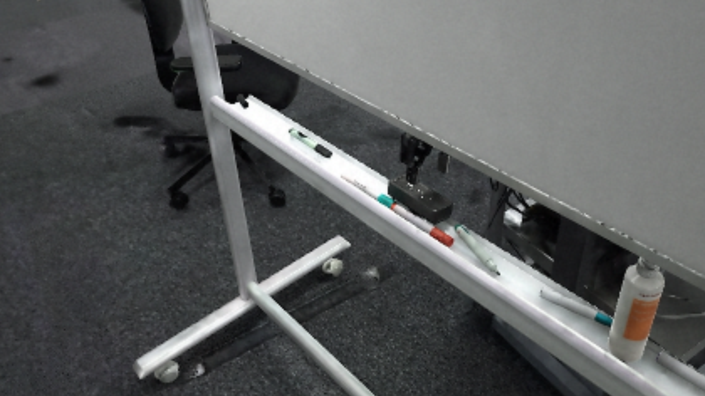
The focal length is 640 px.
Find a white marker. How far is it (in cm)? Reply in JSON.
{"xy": [591, 314], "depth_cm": 95.0}
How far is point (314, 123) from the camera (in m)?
2.923
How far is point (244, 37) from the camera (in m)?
1.314
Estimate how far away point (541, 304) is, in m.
0.987
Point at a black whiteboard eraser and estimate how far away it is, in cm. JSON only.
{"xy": [433, 202], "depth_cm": 114.4}
